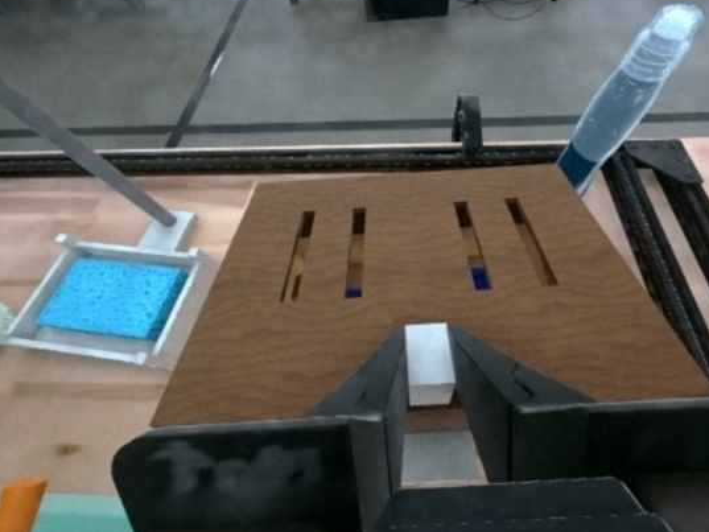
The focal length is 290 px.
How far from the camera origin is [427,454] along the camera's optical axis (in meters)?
0.12

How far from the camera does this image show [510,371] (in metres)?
0.06

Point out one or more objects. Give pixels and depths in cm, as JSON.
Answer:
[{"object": "blue sponge", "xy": [102, 308], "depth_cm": 28.8}, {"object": "blue dish soap bottle", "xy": [584, 153], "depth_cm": 19.0}]

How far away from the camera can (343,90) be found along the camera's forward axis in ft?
5.75

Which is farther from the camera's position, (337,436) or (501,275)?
(501,275)

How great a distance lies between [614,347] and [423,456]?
3.55 inches

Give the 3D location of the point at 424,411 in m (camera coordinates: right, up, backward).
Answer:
(0.026, -0.051, -0.100)

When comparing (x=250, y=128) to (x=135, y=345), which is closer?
(x=135, y=345)

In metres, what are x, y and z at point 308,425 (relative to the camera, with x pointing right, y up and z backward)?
(-0.005, -0.018, -0.035)

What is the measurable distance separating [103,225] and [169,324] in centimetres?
18.0

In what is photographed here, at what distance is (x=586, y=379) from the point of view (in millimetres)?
94

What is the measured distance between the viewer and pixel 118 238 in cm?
35.4

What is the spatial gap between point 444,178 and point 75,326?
1.048 feet

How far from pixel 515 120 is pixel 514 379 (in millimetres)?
1794

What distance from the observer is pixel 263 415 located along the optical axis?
4.37 inches

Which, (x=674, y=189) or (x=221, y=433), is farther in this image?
(x=674, y=189)

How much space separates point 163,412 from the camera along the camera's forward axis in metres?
0.12

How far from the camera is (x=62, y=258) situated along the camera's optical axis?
0.32m
